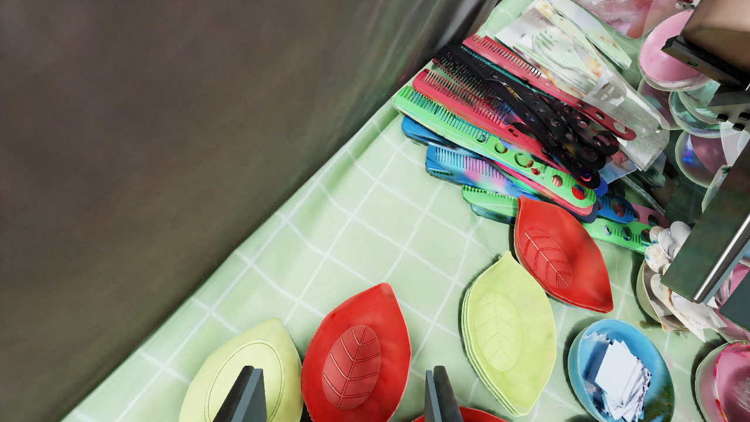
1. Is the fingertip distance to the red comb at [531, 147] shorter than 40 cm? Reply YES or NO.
YES
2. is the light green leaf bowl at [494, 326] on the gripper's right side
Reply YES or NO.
YES
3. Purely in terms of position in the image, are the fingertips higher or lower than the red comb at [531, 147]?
lower
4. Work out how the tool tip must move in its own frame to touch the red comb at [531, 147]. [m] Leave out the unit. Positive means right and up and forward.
(+0.160, +0.047, +0.281)
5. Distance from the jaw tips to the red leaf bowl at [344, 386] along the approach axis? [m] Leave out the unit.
0.127
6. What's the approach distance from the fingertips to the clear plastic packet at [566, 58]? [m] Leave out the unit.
0.355
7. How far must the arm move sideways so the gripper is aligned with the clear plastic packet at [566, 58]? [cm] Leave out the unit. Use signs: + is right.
+21.5
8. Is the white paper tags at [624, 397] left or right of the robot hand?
right
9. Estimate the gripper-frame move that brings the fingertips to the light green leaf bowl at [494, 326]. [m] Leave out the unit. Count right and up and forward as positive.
(+0.105, -0.078, +0.170)
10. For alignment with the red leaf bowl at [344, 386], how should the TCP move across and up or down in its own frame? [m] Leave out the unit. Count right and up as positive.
(-0.011, -0.100)
